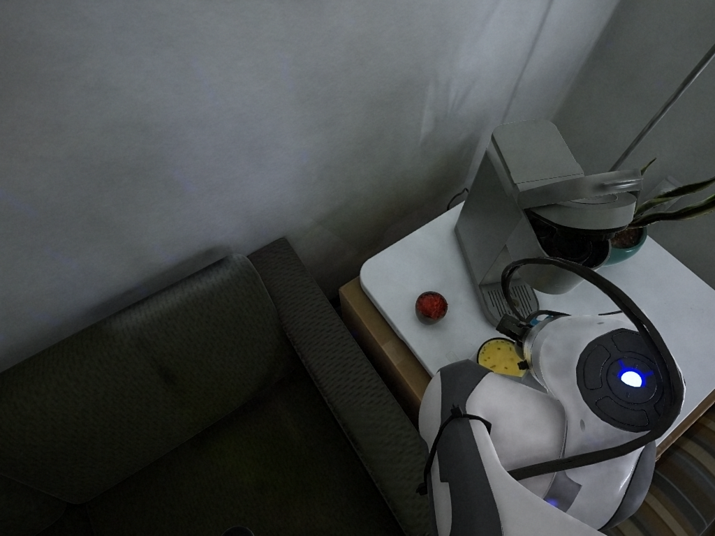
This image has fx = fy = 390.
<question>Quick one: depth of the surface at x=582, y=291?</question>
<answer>The distance from the camera to the surface at x=582, y=291 is 83 centimeters.</answer>
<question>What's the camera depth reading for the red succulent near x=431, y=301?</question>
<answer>The distance from the camera to the red succulent near x=431, y=301 is 75 centimeters.</answer>
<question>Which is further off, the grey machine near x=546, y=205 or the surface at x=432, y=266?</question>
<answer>Ranking the grey machine near x=546, y=205 and the surface at x=432, y=266 by depth, the farther comes out as the surface at x=432, y=266.</answer>
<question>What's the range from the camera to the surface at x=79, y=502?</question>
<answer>Seen from the camera, the surface at x=79, y=502 lies at a depth of 82 centimeters.</answer>
